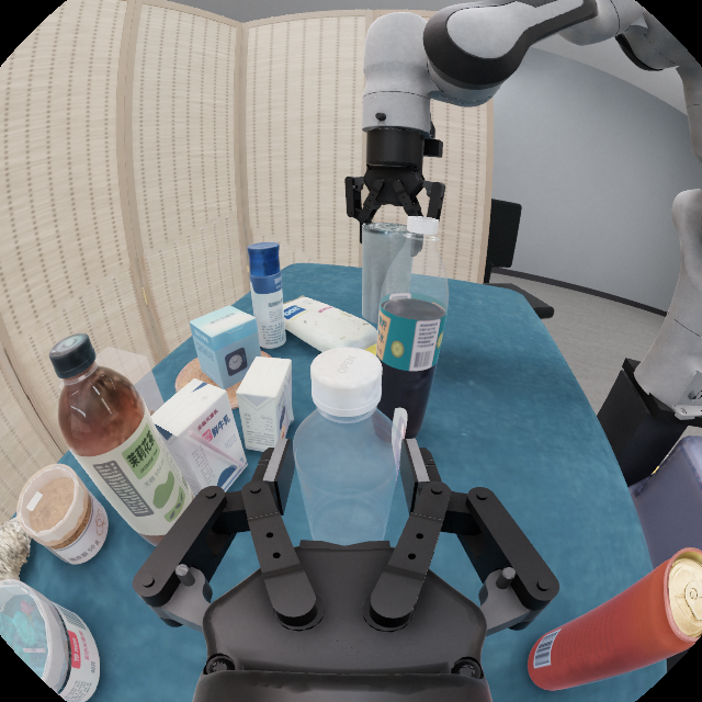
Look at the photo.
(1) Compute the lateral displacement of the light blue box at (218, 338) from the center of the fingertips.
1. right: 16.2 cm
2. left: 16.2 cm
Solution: 2
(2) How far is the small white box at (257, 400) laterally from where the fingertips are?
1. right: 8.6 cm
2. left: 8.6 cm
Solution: 2
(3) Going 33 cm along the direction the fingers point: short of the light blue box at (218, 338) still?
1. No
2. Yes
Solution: 1
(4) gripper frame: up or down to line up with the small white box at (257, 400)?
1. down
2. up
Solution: 1
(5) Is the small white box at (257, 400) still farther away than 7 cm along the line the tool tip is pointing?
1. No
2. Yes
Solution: 2
